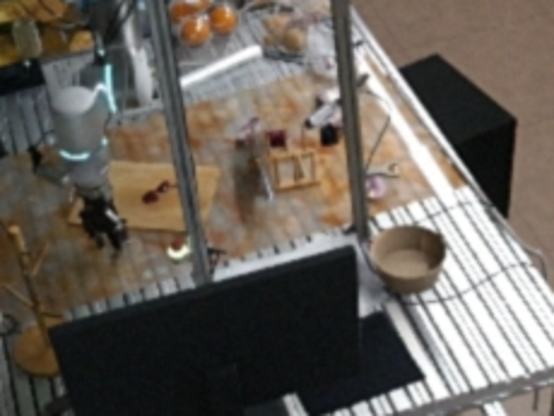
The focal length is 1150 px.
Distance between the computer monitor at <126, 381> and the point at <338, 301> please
Approx. 0.40 m
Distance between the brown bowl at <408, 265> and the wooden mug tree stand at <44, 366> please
Approx. 0.82 m
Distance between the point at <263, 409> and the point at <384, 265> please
Approx. 0.47 m
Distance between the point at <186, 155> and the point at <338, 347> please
Approx. 0.45 m
